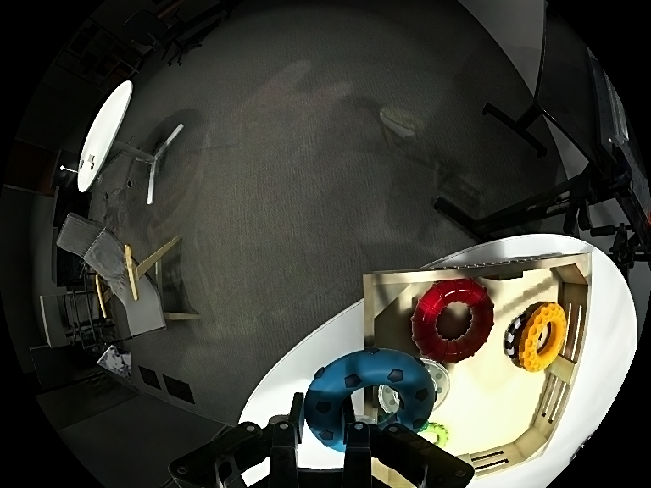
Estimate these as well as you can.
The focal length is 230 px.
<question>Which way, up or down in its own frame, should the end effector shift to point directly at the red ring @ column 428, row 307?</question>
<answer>Up</answer>
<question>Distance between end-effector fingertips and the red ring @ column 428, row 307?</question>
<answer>12.7 cm</answer>
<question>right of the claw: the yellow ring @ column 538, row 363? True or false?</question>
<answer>True</answer>
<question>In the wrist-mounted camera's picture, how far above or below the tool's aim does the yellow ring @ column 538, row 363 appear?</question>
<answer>Down by 2.0 cm</answer>
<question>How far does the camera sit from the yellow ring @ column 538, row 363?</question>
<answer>15.2 cm</answer>
